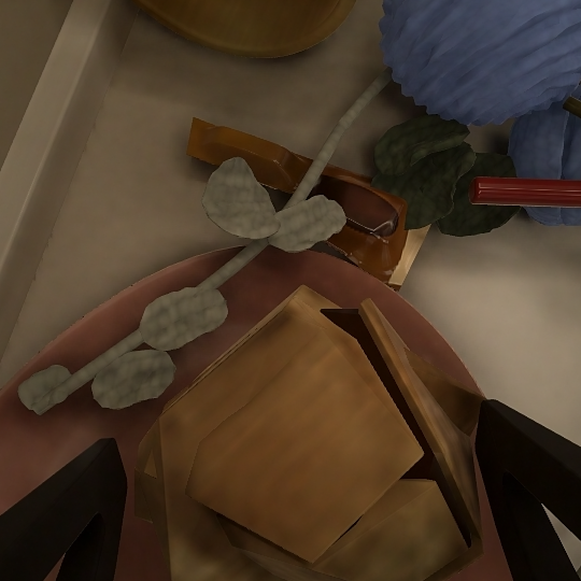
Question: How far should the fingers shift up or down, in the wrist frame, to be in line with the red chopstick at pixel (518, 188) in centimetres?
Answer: 3.5 cm up

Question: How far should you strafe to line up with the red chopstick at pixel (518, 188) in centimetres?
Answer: 6.4 cm right

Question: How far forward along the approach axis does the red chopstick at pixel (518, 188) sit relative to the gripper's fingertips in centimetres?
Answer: 6.0 cm

